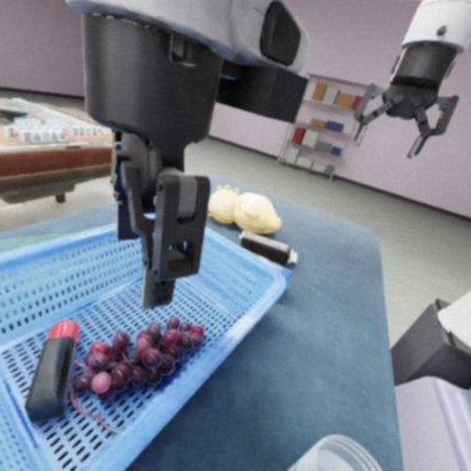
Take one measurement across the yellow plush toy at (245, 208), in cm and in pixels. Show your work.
Real span ≈ 9.7 cm
Opposite edges: (240, 227), (251, 192)
Span in the image = √((251 − 240)² + (227 − 192)²) = 37 px
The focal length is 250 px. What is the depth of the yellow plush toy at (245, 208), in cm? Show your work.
Depth = focal length × real span ÷ span in the image = 250 × 9.7 ÷ 37 = 65.5 cm
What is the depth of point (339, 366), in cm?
37.2
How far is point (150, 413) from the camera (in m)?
0.18
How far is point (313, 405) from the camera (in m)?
0.31
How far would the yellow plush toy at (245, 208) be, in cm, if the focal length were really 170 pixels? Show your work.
Depth = focal length × real span ÷ span in the image = 170 × 9.7 ÷ 37 = 44.6 cm
